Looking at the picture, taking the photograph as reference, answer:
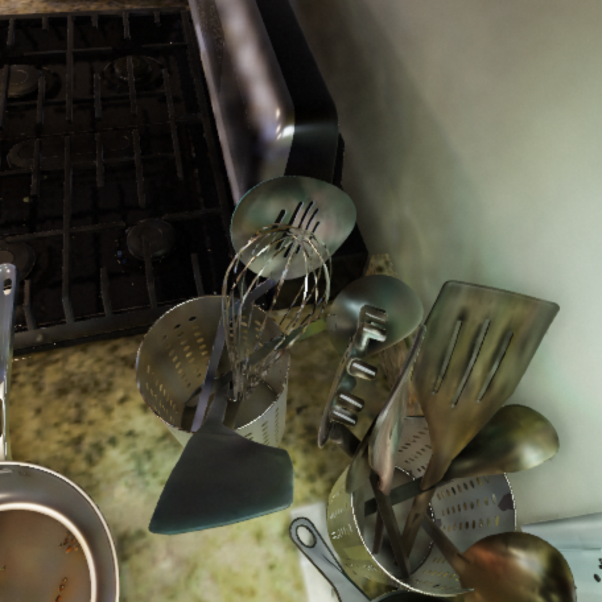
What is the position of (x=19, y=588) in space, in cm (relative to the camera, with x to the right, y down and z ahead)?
(-27.0, 27.6, 40.3)

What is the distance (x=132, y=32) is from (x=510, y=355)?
3.280 ft

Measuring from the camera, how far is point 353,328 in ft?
1.03

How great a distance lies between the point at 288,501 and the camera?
217mm

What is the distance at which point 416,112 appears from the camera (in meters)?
0.40

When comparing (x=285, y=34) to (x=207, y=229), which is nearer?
(x=285, y=34)

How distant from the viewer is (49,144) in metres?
0.73

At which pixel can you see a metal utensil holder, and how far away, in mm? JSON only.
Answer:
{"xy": [205, 317], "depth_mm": 402}

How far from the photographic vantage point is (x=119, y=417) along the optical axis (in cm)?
49.5

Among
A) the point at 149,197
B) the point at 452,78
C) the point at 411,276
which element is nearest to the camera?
the point at 452,78

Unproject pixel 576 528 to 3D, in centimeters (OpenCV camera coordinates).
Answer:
(18.3, 15.1, 26.9)

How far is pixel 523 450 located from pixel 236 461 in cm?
19.9

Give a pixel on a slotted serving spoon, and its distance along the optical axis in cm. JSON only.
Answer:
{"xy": [258, 206], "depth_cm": 34.9}

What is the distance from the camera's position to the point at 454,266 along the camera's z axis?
37.7 centimetres

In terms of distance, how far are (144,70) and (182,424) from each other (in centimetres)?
71.1

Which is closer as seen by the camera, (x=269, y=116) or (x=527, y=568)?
(x=527, y=568)

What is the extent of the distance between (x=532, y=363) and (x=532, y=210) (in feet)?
0.35

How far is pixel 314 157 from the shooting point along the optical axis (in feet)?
1.22

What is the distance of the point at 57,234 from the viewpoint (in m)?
0.59
